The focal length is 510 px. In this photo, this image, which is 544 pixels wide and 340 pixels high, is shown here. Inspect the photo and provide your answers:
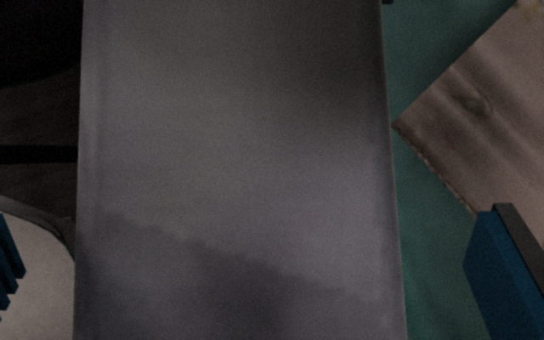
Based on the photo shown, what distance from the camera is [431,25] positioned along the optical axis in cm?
21.0

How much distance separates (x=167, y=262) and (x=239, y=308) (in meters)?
0.02

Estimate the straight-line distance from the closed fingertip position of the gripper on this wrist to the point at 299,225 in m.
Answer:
0.01

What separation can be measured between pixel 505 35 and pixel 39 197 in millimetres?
809

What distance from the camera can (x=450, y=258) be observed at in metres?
0.22

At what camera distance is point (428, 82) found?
0.690 ft

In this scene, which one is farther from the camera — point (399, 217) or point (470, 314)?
point (399, 217)

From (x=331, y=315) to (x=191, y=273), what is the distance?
0.03 metres

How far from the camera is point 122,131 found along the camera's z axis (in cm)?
10.7

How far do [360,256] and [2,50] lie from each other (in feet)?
1.45

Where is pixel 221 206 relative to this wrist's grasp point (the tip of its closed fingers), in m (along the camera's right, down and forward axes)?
(-0.004, -0.006, 0.003)

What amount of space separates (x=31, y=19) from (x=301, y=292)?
1.443ft

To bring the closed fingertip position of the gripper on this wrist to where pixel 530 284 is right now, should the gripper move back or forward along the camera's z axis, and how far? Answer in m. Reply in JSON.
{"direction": "back", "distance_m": 0.020}

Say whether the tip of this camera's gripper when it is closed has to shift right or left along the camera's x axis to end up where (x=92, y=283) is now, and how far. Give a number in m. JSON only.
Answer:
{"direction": "left", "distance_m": 0.030}

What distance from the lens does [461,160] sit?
0.17 meters

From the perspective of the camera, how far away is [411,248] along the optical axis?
23.7 cm

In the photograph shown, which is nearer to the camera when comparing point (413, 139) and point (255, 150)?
point (255, 150)

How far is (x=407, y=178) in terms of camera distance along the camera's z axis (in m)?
0.22

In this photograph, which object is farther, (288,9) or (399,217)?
(399,217)

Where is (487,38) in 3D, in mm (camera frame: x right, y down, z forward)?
(76, -46, 180)

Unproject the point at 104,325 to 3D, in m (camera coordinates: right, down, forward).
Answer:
(-0.033, 0.031, 0.101)

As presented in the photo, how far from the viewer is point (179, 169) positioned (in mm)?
106

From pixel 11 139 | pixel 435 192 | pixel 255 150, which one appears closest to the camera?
pixel 255 150

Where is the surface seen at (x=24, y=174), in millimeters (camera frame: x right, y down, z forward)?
(-409, 8, 842)

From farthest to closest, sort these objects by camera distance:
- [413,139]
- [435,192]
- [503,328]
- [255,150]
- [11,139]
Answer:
[11,139] > [435,192] > [413,139] > [255,150] > [503,328]

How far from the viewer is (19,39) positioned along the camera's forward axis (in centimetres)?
44.8

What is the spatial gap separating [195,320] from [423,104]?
0.12 m
